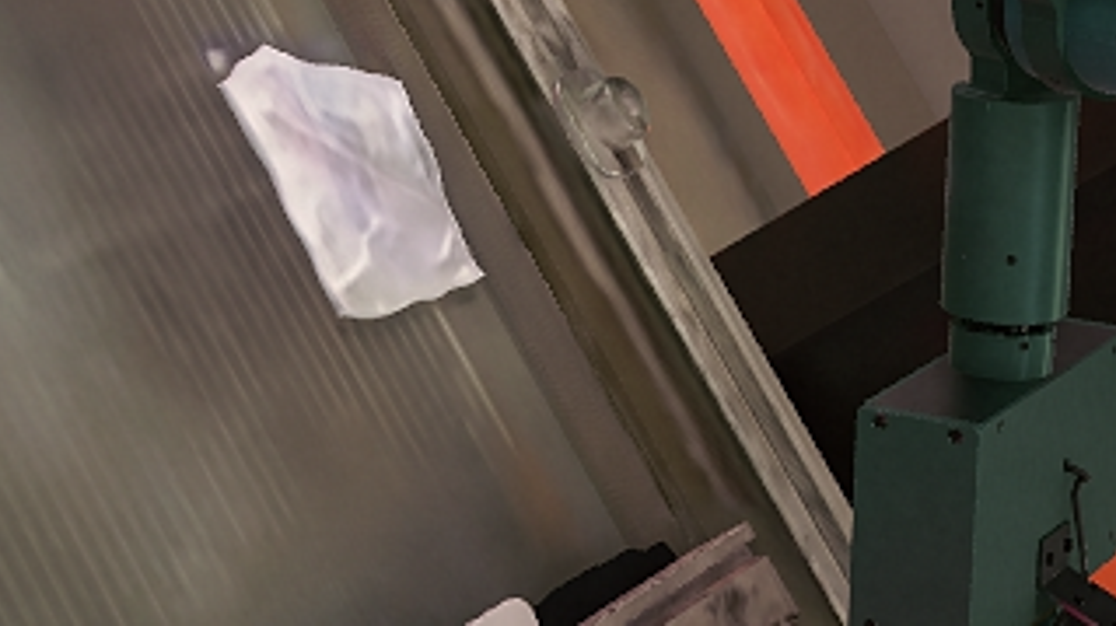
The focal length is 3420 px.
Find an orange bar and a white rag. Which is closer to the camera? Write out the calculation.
Orange bar: at (844, 134), depth ≈ 225.4 cm
White rag: at (404, 232), depth ≈ 137.5 cm
Compare the depths: 137.5 < 225.4
Closer: white rag
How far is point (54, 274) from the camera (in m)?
1.22
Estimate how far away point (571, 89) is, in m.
1.46
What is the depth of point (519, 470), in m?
1.36
